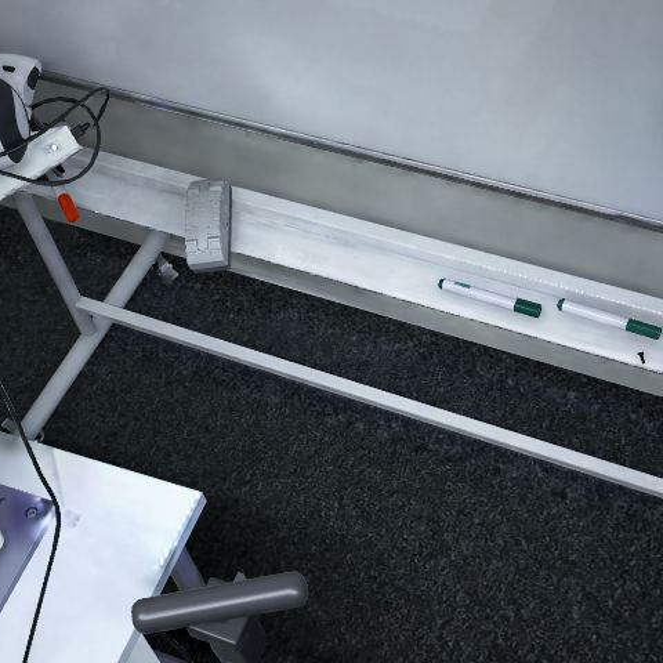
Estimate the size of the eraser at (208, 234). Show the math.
True span ≈ 13.7 cm
Opposite edges: (208, 179), (208, 272)
Apparent span = 272 − 179 = 93 px
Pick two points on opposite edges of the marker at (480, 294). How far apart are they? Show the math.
True span ≈ 10.7 cm
Opposite edges: (439, 283), (513, 304)
Apparent span = √((513 − 439)² + (304 − 283)²) = 77 px
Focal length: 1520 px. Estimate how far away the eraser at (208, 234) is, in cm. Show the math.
Depth = focal length × true span / apparent span = 1520 × 13.7 / 93 = 223.9 cm
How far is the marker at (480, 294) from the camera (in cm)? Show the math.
Depth = focal length × true span / apparent span = 1520 × 10.7 / 77 = 211.2 cm
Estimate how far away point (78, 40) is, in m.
2.069
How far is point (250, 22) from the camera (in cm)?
186.1
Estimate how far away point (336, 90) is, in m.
1.882
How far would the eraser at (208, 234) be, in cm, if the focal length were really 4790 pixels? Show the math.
Depth = focal length × true span / apparent span = 4790 × 13.7 / 93 = 705.6 cm
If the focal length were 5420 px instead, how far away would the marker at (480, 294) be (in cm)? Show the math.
Depth = focal length × true span / apparent span = 5420 × 10.7 / 77 = 753.2 cm
